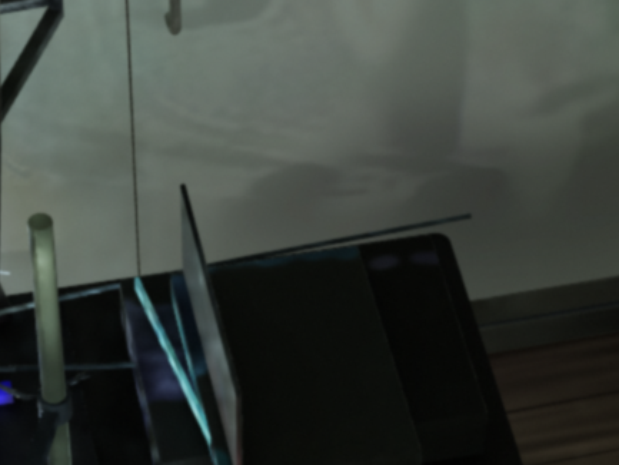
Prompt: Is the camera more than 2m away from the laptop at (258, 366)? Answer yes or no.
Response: yes

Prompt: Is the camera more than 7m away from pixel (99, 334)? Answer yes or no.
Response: no

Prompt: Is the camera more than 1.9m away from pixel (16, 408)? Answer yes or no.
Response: yes

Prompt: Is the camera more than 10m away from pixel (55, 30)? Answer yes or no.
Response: no

